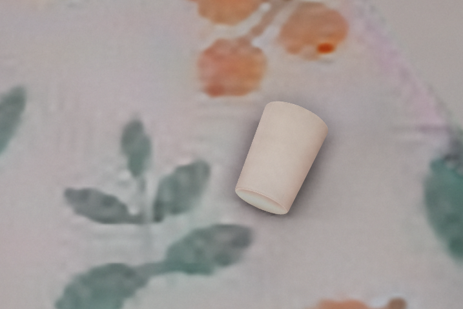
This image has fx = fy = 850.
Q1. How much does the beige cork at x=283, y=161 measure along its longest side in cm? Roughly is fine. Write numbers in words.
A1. three centimetres

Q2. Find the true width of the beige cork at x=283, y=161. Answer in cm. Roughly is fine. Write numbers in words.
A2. two centimetres

